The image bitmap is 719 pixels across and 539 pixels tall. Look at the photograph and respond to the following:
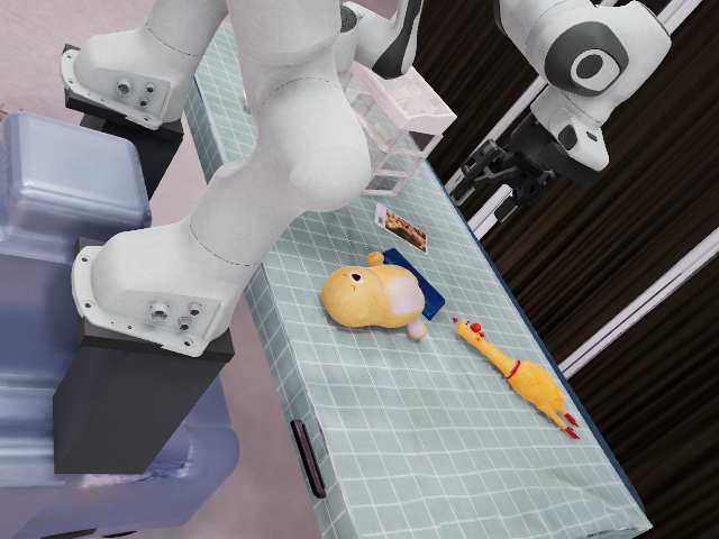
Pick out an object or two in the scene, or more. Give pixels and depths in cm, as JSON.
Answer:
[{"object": "rubber chicken", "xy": [538, 391], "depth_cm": 130.7}, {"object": "postcard", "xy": [406, 228], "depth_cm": 154.2}, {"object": "yellow plush toy", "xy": [385, 293], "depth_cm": 114.9}]

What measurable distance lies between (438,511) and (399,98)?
832mm

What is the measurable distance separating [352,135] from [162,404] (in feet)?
1.74

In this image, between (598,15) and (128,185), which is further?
(128,185)

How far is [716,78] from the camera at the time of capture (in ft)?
5.37

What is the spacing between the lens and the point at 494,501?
107.8 centimetres

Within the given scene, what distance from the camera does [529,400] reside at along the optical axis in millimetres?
1329

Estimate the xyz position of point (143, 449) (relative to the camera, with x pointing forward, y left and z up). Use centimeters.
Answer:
(109.1, 34.2, -28.5)

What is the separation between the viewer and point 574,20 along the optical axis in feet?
2.57

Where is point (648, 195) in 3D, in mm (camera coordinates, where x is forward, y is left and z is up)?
(1682, -704, 179)

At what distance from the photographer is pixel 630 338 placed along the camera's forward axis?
1.58 meters

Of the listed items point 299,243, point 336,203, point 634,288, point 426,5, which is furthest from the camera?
point 426,5

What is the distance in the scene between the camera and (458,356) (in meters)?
1.31

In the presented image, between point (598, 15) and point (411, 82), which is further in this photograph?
point (411, 82)

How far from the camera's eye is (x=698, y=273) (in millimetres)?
1490

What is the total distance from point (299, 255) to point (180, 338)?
372 millimetres

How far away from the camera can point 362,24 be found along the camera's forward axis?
1288mm

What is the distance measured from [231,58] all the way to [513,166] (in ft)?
3.06
